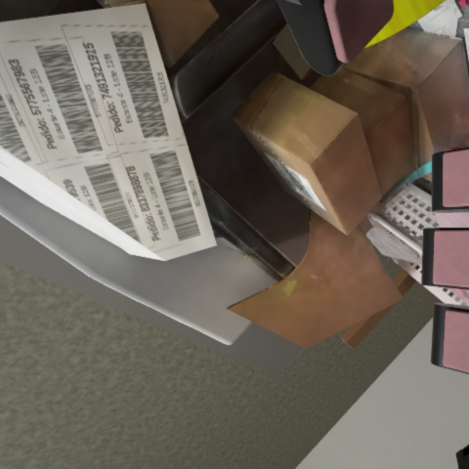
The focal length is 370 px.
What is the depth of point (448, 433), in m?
1.491
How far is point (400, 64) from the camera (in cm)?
38.7
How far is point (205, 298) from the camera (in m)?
0.459
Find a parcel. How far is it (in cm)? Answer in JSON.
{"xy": [345, 181], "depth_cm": 38.1}
